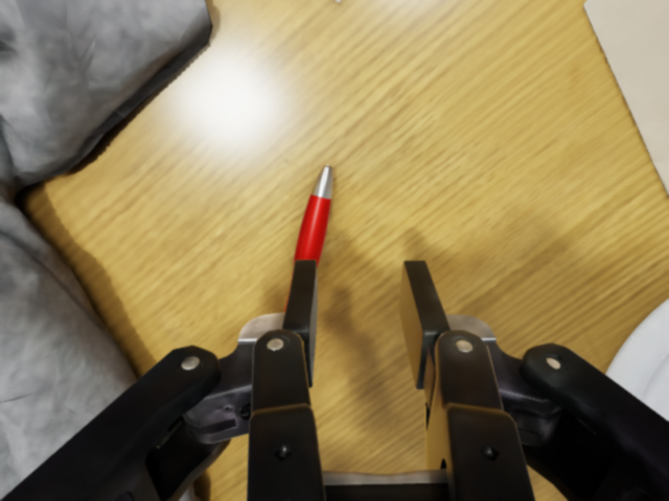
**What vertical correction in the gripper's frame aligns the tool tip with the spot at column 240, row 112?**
It's 4.3 cm up in the gripper's frame.

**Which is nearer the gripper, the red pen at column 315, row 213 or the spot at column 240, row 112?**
Looks like the red pen at column 315, row 213.

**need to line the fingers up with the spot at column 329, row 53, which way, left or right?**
Easy: left.

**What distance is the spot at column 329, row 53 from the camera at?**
Maybe 18.3 cm.

